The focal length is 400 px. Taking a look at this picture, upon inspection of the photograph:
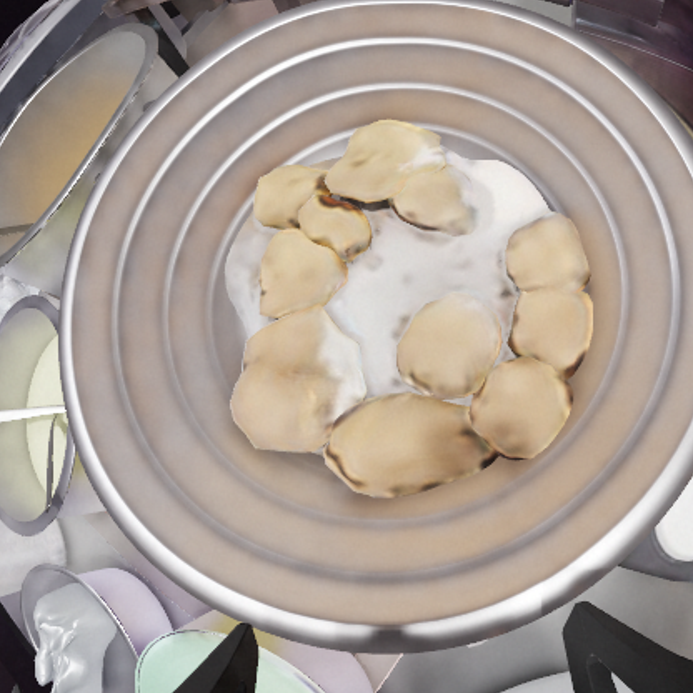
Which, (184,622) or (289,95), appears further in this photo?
(184,622)

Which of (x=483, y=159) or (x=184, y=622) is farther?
(x=184, y=622)

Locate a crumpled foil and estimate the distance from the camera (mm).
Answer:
(75, 633), 287 mm

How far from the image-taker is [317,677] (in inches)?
10.55

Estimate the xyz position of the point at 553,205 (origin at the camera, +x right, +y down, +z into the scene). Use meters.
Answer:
(0.132, -0.092, 0.224)

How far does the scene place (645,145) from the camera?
14.9 cm

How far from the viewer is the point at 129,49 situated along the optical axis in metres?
0.344

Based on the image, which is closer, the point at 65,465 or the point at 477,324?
the point at 477,324

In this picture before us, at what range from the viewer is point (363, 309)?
0.250 m

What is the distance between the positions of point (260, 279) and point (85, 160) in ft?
0.599

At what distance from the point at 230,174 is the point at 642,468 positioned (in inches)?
11.87

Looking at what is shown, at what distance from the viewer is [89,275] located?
0.208 metres

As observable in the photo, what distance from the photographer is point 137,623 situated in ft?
1.140

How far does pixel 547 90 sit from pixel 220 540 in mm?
302

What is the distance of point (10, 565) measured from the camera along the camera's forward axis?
358 millimetres

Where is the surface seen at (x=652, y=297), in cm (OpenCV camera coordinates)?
(15.2, -2.6, 15.9)

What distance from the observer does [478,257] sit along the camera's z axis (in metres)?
0.237

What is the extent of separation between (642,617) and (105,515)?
0.665 m
